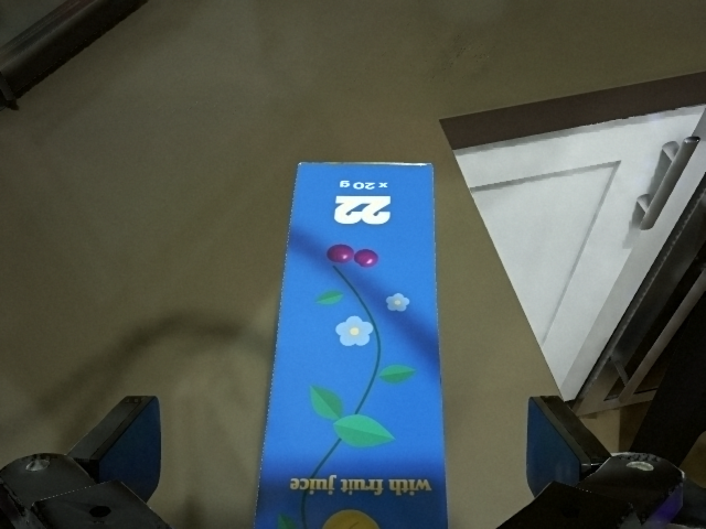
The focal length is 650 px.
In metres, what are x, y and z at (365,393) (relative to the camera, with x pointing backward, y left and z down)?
(-0.209, -0.004, 0.042)

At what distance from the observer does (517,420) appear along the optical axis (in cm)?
37.8

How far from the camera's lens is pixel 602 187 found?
0.680 meters

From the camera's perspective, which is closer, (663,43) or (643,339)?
(663,43)

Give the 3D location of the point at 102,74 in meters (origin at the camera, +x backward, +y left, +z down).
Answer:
(-0.585, 0.226, -0.171)

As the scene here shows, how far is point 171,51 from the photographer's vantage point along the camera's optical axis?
60.1cm

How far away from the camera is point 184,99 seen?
1.835ft

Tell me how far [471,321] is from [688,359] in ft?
2.468

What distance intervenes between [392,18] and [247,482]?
1.473 feet

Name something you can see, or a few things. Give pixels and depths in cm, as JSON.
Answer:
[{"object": "blue box", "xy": [330, 416], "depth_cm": 20.6}]

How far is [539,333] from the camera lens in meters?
0.925

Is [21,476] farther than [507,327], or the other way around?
[507,327]

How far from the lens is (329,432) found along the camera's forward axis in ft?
0.664

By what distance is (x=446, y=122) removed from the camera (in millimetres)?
538

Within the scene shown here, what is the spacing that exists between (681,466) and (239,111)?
1.151 metres

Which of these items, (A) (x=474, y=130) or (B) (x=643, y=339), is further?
(B) (x=643, y=339)

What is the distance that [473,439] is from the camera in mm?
373

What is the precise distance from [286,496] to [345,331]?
58 millimetres
